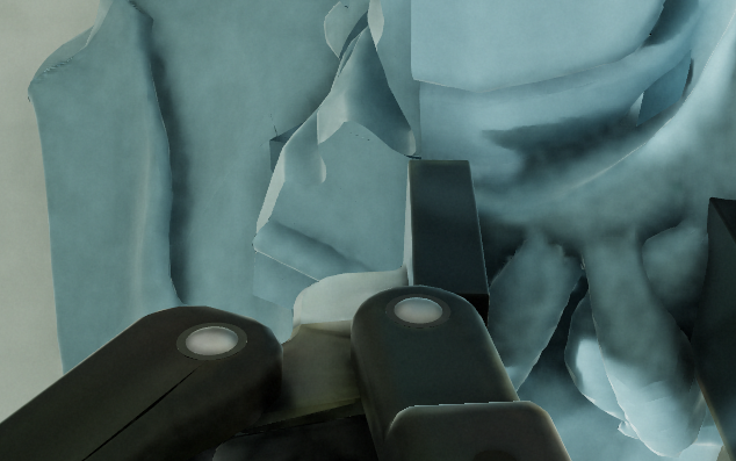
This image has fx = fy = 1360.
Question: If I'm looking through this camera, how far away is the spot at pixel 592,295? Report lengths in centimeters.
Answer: 15.8 cm

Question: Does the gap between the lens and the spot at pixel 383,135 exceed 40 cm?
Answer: no

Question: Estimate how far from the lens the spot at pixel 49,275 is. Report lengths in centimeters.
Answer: 37.4 cm

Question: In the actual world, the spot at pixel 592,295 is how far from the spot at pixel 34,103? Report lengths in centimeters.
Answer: 16.3 cm

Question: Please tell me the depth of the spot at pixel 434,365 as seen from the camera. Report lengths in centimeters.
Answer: 11.3 cm

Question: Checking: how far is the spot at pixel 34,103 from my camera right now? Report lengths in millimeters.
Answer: 285 mm

